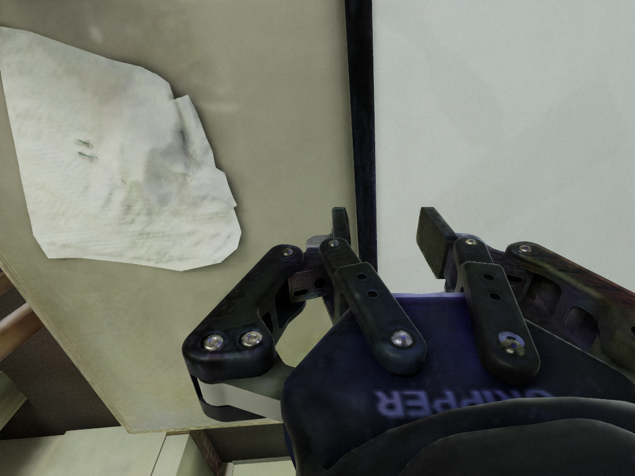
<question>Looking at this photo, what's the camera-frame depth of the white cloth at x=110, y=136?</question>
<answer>272 mm</answer>
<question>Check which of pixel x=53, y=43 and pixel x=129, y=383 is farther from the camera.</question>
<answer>pixel x=129, y=383</answer>
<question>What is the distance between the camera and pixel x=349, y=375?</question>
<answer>74 mm</answer>
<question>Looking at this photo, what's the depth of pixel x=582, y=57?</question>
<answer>239 mm</answer>
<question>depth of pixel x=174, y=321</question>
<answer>393 mm</answer>
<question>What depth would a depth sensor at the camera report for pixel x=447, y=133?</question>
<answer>266 mm</answer>
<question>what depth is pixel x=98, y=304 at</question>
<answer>376 mm</answer>
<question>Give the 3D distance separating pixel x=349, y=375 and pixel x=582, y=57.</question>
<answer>308 mm</answer>
